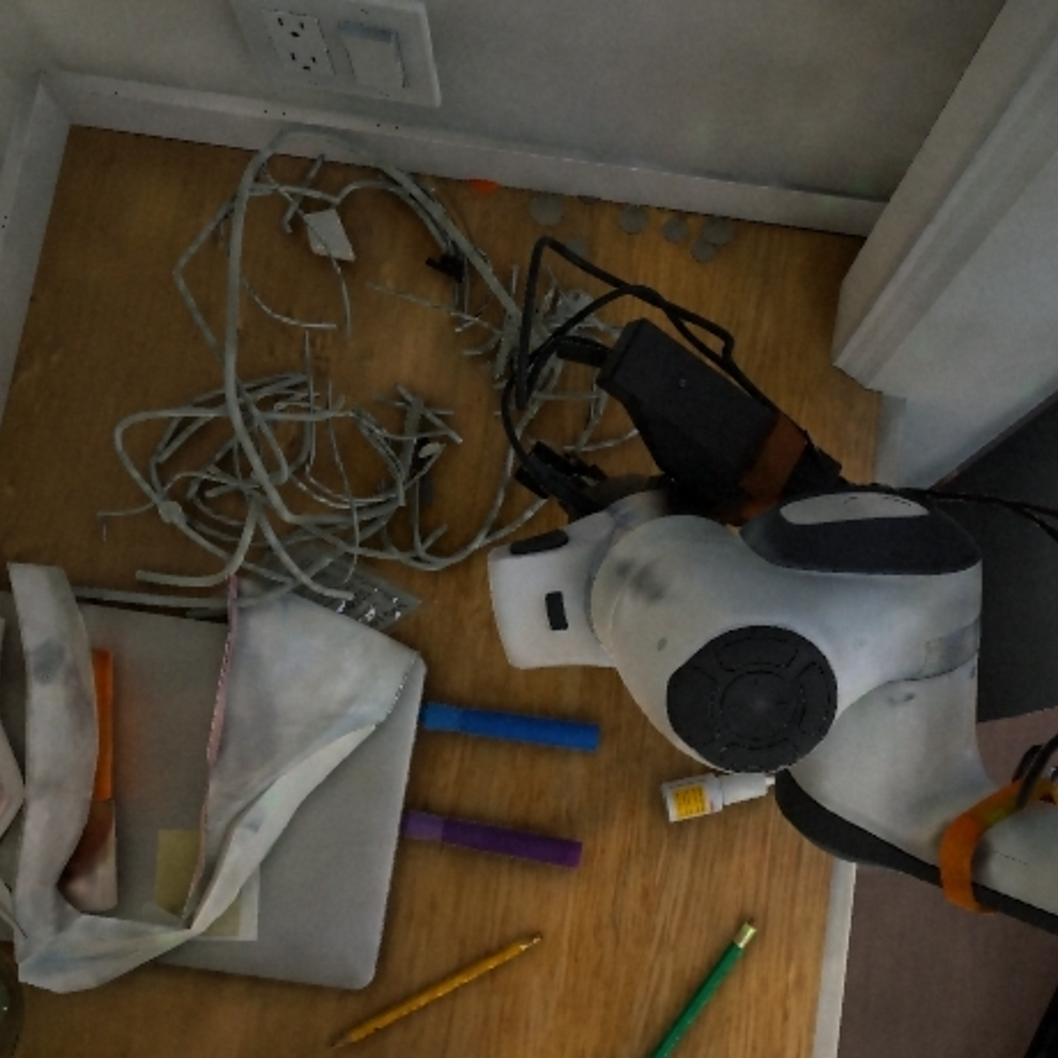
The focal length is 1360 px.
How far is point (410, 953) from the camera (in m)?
0.886
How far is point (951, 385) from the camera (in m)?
0.929
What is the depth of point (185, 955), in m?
0.865
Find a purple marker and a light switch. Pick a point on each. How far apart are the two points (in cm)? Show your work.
Purple marker: pixel (555, 852), depth ≈ 88.3 cm
Light switch: pixel (376, 44), depth ≈ 79.4 cm
Difference across the image ≈ 50.3 cm
Depth difference = 88.3 - 79.4 = 8.9 cm
Total distance = √(difference across the image² + depth difference²) = √(50.3² + 8.9²) = 51.1 cm
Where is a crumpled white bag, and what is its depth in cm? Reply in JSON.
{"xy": [320, 709], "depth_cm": 87.2}
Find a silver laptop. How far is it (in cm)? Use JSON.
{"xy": [286, 918], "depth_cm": 86.9}
